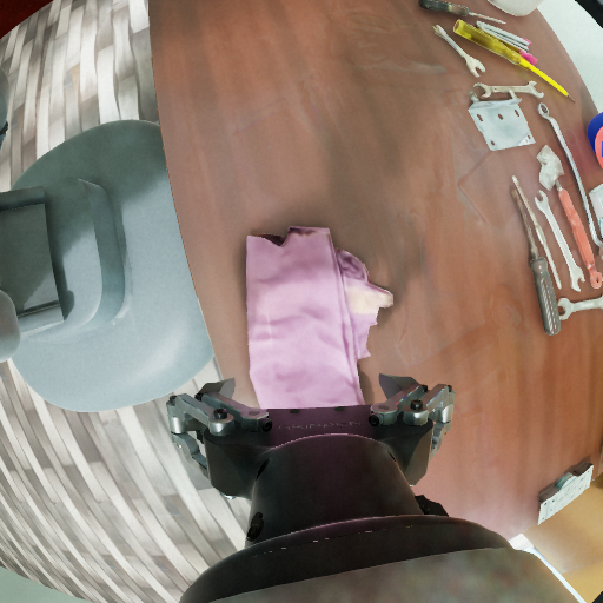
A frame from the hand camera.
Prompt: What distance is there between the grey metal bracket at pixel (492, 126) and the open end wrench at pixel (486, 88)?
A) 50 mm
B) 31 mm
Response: A

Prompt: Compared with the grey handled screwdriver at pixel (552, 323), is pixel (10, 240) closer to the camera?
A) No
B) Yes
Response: A

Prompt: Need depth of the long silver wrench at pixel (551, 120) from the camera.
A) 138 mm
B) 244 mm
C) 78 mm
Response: B

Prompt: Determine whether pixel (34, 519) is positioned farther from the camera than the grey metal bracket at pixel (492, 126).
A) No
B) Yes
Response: B

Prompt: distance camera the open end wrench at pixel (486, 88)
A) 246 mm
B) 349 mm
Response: A

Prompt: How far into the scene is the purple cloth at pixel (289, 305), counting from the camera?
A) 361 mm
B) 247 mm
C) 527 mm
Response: B

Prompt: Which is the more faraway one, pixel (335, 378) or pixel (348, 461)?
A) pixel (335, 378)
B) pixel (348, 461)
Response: A

